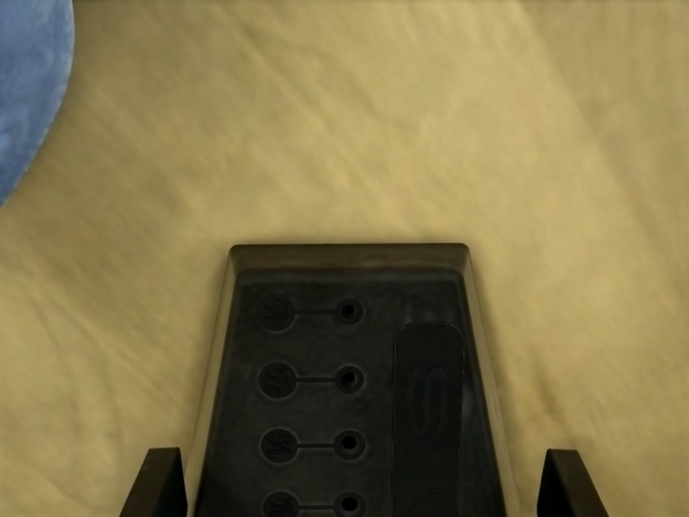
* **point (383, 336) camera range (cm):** 13
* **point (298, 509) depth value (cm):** 14
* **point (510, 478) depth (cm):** 16
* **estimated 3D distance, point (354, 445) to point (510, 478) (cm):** 5
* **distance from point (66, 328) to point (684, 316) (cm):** 16
